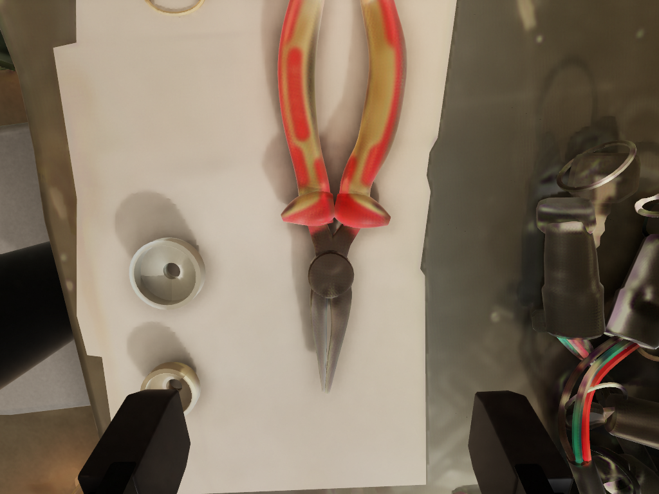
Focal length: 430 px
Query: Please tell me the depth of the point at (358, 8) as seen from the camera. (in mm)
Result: 168 mm
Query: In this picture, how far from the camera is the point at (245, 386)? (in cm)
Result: 19.8 cm
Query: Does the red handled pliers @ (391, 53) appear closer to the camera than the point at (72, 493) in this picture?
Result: Yes
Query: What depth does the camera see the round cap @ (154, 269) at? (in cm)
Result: 18.2 cm
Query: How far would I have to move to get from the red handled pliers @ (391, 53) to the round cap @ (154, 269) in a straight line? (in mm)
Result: 128 mm
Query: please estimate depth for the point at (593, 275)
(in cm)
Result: 17.0 cm
